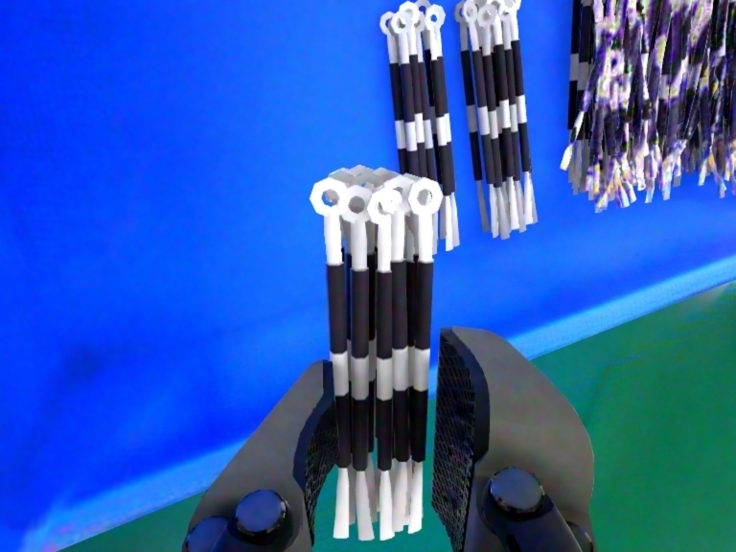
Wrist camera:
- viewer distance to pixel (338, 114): 8 inches.
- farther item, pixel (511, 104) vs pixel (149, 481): Pixel (511, 104).
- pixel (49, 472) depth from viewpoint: 6 inches.
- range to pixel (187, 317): 8 inches.
